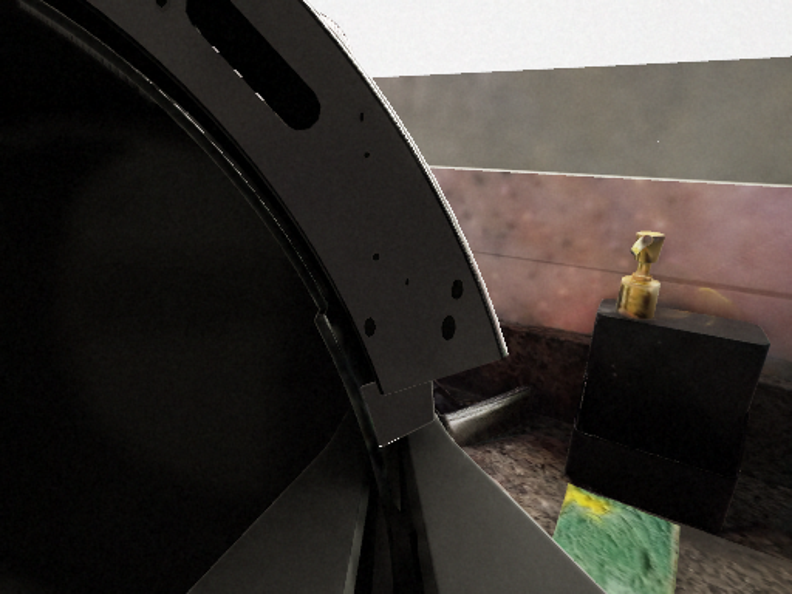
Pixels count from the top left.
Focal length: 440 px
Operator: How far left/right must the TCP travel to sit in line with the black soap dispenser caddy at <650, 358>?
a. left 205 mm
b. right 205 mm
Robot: b
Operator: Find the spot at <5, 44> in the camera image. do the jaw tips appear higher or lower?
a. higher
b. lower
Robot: b
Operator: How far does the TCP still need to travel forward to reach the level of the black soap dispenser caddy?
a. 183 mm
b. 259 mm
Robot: a
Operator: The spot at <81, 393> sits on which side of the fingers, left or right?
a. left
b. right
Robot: a
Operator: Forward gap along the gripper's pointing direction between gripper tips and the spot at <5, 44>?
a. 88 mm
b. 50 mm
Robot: b
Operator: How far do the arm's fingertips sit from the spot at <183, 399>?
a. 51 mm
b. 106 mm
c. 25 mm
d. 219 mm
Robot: b
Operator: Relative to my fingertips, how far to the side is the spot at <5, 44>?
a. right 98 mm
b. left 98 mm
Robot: b
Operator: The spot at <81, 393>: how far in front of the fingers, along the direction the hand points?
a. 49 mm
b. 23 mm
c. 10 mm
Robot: a
